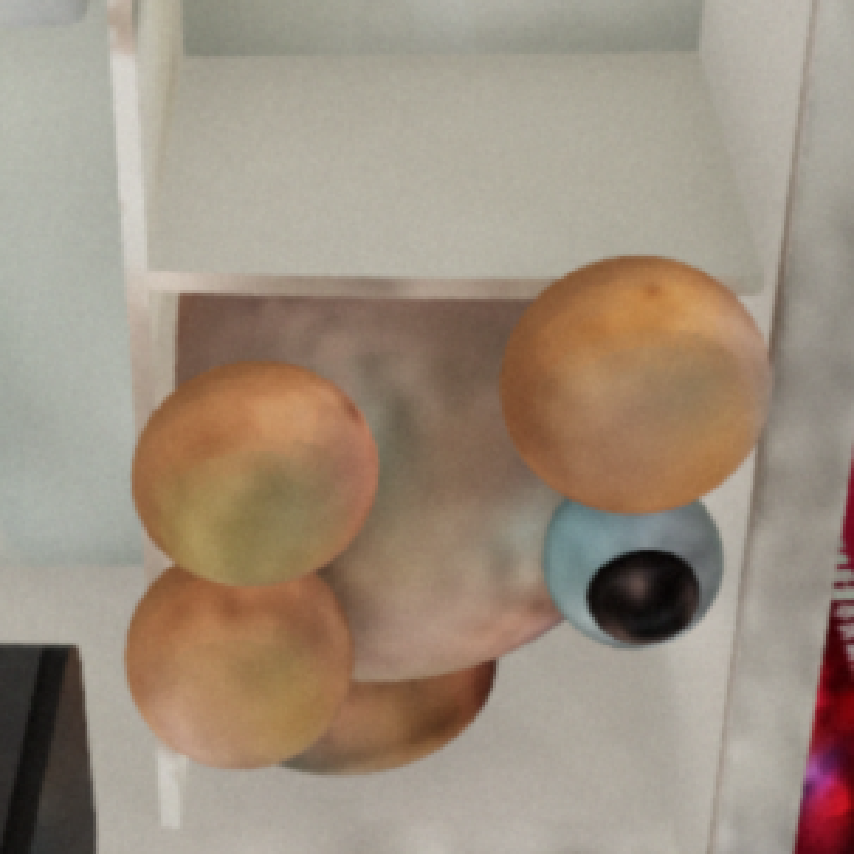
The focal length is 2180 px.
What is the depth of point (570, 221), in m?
0.17
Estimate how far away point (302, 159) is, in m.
0.18
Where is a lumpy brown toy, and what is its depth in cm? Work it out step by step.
Position in the image: (455, 503)
Opposite edges: (155, 544), (701, 498)
Size in pixels = √((701 − 155)² + (544 − 498)²) = 548 px
Actual size ≈ 4.0 cm
Depth = focal length × actual size ÷ size in pixels = 2180 × 4.0 ÷ 548 = 15.9 cm
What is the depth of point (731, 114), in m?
0.18
